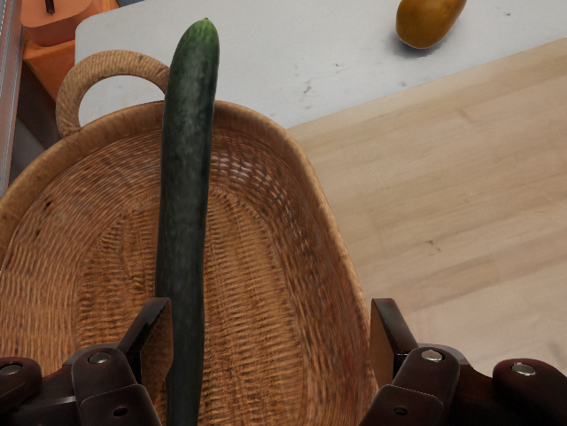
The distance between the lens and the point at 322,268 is 14.7 in.
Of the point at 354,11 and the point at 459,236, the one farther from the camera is the point at 354,11.
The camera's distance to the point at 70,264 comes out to 17.2 in.
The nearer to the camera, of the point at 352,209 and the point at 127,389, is the point at 127,389.
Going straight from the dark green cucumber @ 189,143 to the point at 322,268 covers 5.4 in.
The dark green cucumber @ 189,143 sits 14.9 in from the camera.
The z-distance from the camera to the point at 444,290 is 15.1 in.
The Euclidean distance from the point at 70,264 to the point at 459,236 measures 13.0 in.
